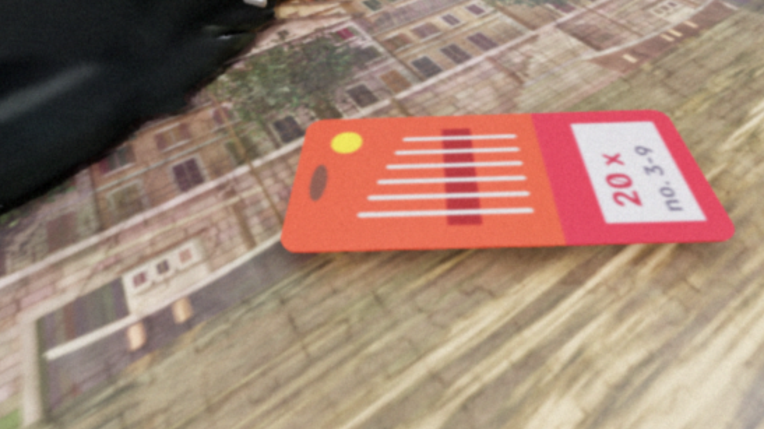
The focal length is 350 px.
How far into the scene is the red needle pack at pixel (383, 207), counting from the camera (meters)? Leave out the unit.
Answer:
0.076
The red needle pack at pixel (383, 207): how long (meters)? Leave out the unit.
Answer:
0.094
